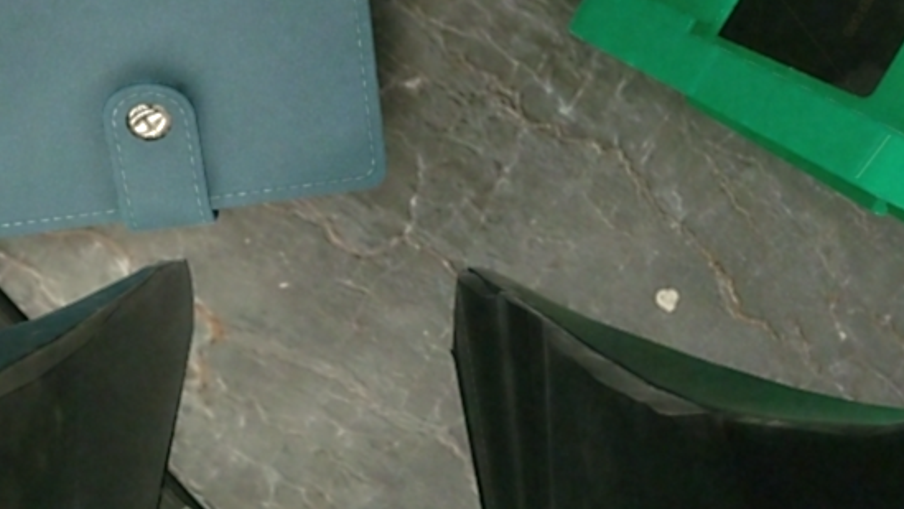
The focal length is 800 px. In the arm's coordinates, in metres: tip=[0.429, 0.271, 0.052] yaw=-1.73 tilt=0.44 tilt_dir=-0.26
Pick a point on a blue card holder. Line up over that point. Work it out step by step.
Blue card holder: pixel (121, 89)
Spot straight below the gripper: (309, 125)
Error right in the picture: about -0.041 m
Error up in the picture: about 0.011 m
Picture right, in the arm's axes = (cos(yaw), sin(yaw)) = (cos(-1.73), sin(-1.73)) = (-0.159, -0.987)
Picture up, in the arm's axes = (-sin(yaw), cos(yaw)) = (0.987, -0.159)
Move = error right * picture right + error up * picture up = -0.041 * (-0.159, -0.987) + 0.011 * (0.987, -0.159) = (0.017, 0.039) m
Target = tip + move = (0.429, 0.271) + (0.017, 0.039) = (0.446, 0.310) m
Length of the move = sqrt(0.017^2 + 0.039^2) = 0.043 m
Already lined up (within 0.02 m)? 0.043 >= 0.02, so no
